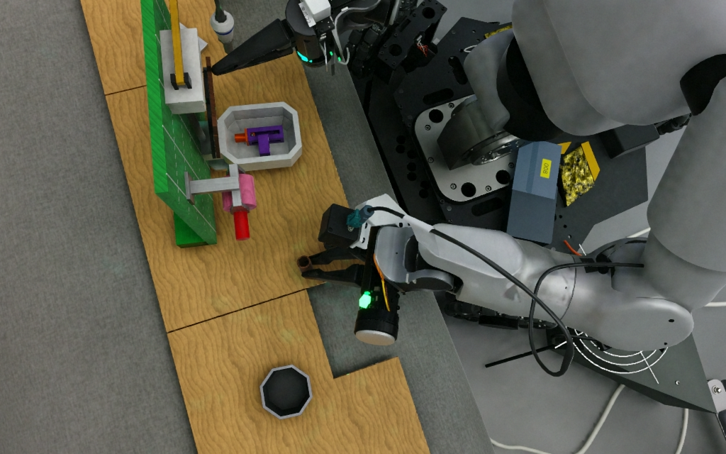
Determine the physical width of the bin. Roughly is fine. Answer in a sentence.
Measured across, the bin comes to 2 in.

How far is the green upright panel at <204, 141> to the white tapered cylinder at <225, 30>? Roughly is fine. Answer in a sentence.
The vector from the green upright panel at <204, 141> to the white tapered cylinder at <225, 30> has a length of 6 in.

